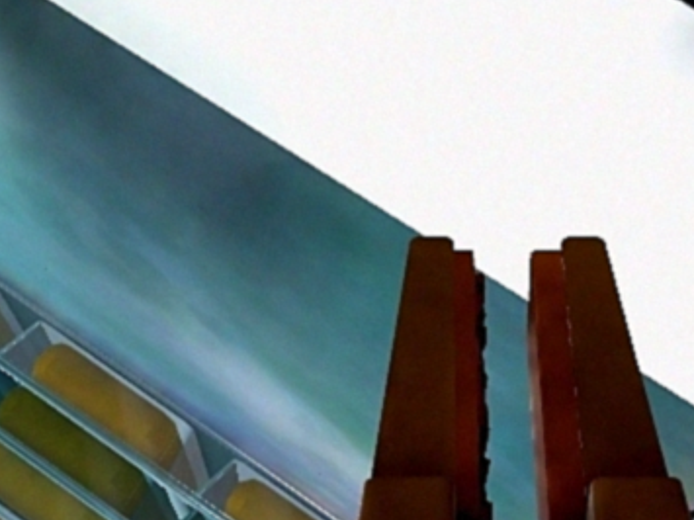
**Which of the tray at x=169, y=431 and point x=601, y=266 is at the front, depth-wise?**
point x=601, y=266

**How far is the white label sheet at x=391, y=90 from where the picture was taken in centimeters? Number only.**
20.3

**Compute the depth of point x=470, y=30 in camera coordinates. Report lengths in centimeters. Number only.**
17.5

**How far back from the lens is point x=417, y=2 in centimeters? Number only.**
17.8

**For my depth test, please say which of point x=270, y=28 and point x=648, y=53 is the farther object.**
point x=270, y=28

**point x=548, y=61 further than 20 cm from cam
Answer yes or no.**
no

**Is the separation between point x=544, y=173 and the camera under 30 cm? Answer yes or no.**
yes

